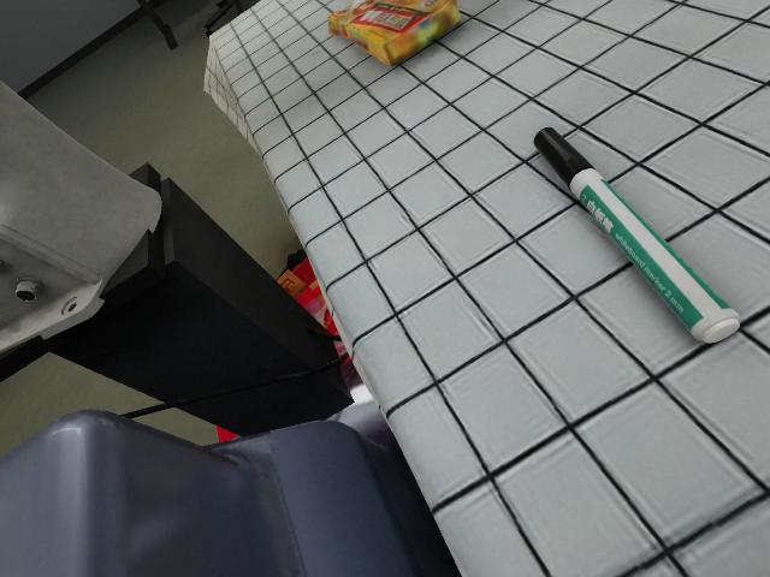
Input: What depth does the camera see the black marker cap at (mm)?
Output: 226
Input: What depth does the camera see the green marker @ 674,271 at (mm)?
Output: 175
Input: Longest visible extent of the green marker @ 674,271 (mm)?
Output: 100
